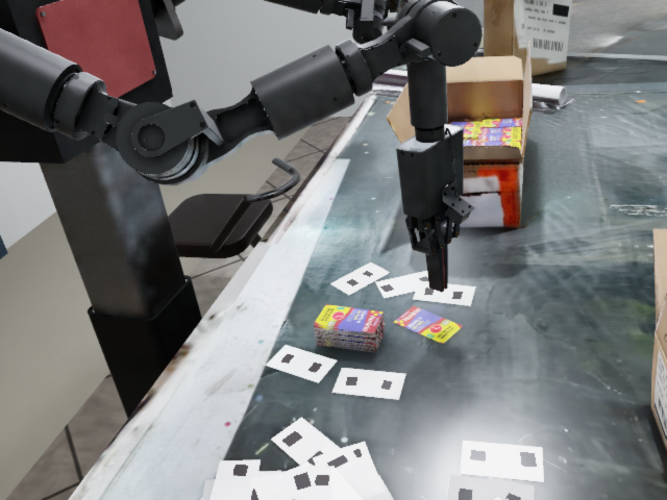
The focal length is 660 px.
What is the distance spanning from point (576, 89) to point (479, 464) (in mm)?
1349

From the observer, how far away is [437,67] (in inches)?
30.15

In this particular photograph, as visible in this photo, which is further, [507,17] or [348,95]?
[507,17]

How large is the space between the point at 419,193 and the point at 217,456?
0.408 metres

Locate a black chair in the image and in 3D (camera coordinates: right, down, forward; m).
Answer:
(235, 222), at (-0.308, -0.086, 2.050)

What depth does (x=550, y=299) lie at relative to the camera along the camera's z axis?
990 millimetres

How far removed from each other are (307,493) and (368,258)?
0.506 m

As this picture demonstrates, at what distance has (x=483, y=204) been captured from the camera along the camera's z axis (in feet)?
3.857

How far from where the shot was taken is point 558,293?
1.001 metres

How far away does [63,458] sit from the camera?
2.011m

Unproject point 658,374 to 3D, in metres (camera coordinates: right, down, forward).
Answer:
(0.360, 0.138, 0.728)

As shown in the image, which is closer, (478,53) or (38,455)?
(38,455)

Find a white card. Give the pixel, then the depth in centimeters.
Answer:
(473, 454), 75.1 centimeters

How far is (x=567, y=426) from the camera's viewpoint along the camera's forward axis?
773 millimetres

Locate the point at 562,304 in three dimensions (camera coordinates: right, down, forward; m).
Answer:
(0.340, 0.081, 0.976)

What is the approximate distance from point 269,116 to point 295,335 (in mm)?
400

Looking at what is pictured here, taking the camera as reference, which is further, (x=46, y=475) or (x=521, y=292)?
(x=46, y=475)

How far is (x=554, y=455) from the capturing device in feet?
2.425

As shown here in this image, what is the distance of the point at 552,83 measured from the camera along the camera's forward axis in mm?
1853
